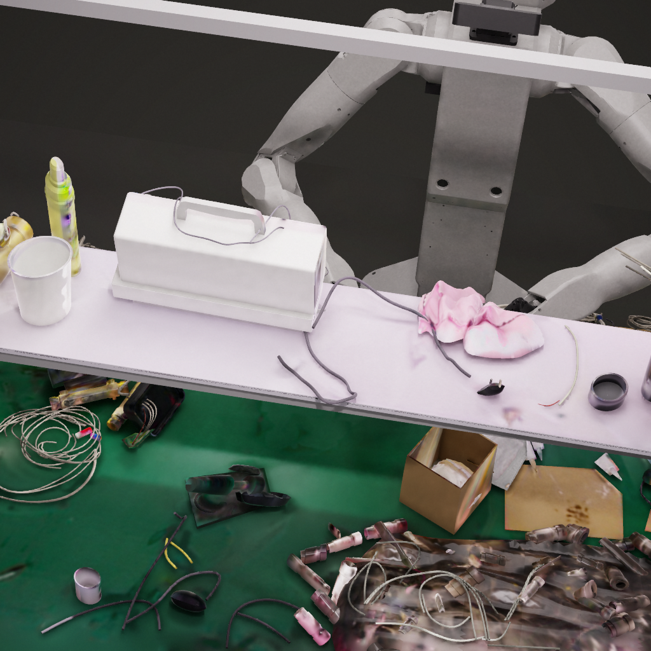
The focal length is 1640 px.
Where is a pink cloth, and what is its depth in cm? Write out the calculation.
Pixel: (472, 324)
Opposite edges: (420, 300), (538, 347)
Size in pixels = √((538 - 420)² + (347 - 300)²) = 127 px
True size ≈ 24.7 cm
Distance from the camera = focal length × true size / size in pixels = 1640 × 24.7 / 127 = 319.0 cm
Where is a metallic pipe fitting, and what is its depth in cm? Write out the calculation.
Pixel: (292, 562)
Opposite edges: (288, 557), (328, 593)
Size in pixels = √((328 - 288)² + (593 - 557)²) = 54 px
True size ≈ 11.0 cm
Distance from the camera = focal length × true size / size in pixels = 1640 × 11.0 / 54 = 334.1 cm
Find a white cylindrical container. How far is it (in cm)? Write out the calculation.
Pixel: (41, 294)
Opposite edges: (39, 236), (39, 325)
Size in pixels = 325 - 236 = 89 px
True size ≈ 17.0 cm
Distance from the camera = focal length × true size / size in pixels = 1640 × 17.0 / 89 = 313.3 cm
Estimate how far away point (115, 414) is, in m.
3.54
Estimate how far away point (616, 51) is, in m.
3.47
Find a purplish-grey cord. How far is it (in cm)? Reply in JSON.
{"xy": [330, 292], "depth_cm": 314.4}
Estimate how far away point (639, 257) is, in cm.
339.0
